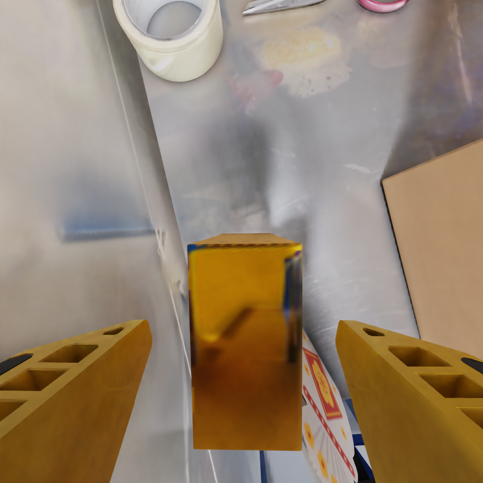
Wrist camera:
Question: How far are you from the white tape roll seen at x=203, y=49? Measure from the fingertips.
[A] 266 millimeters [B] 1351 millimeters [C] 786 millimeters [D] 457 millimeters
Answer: [A]

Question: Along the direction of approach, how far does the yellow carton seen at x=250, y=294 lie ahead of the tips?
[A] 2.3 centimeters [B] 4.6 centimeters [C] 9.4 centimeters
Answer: [A]

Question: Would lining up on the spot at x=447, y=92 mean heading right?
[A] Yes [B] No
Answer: [A]

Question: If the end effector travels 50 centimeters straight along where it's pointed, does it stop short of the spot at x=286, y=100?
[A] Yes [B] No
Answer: [B]

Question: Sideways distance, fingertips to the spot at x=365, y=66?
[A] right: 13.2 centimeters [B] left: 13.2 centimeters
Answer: [A]

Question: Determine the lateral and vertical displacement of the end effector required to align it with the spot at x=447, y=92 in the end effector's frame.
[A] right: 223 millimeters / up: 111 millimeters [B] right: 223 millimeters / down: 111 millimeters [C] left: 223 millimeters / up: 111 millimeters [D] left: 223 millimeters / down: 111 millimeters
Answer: [A]

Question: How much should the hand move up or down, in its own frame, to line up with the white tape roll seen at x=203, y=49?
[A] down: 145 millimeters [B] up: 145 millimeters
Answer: [B]

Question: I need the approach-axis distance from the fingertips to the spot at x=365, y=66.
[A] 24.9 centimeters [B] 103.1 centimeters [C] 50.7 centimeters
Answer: [A]

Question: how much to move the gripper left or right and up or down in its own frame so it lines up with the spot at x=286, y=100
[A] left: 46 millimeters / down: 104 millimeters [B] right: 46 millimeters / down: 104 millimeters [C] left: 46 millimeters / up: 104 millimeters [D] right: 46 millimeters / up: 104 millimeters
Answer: [D]

